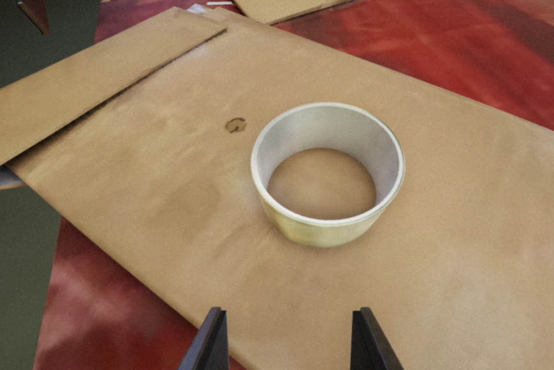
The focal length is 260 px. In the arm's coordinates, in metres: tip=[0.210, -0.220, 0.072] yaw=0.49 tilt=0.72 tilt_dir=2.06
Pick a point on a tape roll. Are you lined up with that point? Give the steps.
Tape roll: at (353, 132)
Going straight down, the gripper lands at: (290, 340)
Error right in the image ≈ 0.045 m
Error up in the image ≈ 0.127 m
Image right, in the arm's axes = (cos(yaw), sin(yaw)) = (cos(0.49), sin(0.49)) = (0.882, 0.471)
Image up, in the arm's axes = (-sin(yaw), cos(yaw)) = (-0.471, 0.882)
Move = error right × image right + error up × image up = 0.045 × (0.882, 0.471) + 0.127 × (-0.471, 0.882) = (-0.020, 0.133) m
Goal = tip + move = (0.210, -0.220) + (-0.020, 0.133) = (0.190, -0.087) m
Length of the move = √((-0.020)² + 0.133²) = 0.134 m
Lined up (within 0.02 m)? 0.134 ≥ 0.02, so no
